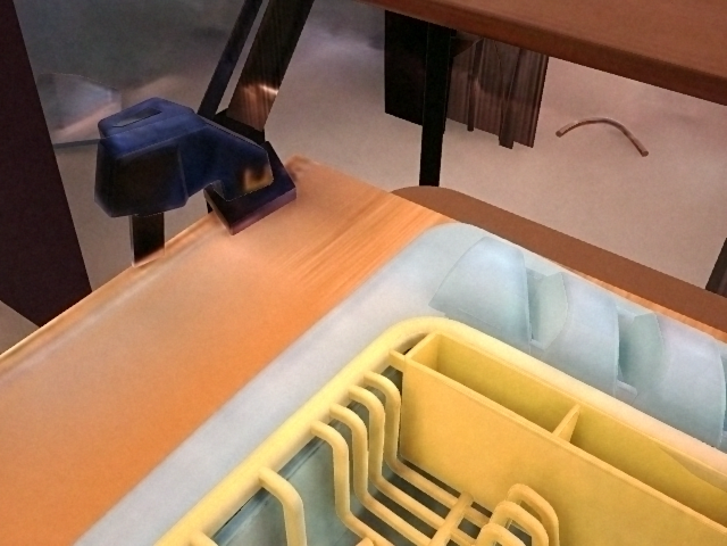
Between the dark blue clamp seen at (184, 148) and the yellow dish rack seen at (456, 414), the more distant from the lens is the dark blue clamp.
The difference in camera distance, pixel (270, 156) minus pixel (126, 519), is 28 cm.
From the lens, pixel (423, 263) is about 29 cm away.
